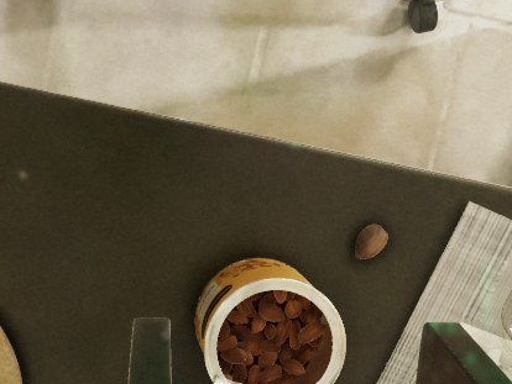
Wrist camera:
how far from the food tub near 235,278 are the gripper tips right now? 13.1 in
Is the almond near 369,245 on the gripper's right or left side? right
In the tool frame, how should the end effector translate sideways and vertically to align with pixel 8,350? left 4.8 in, down 6.2 in
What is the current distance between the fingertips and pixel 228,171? 14.2 in
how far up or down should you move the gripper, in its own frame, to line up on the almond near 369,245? down 3.6 in
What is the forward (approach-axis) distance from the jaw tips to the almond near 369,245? 13.6 in
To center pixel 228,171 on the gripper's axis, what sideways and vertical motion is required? right 0.9 in, down 1.8 in
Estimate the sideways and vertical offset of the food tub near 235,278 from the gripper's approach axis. right 0.9 in, down 4.1 in
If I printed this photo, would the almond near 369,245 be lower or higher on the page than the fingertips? higher
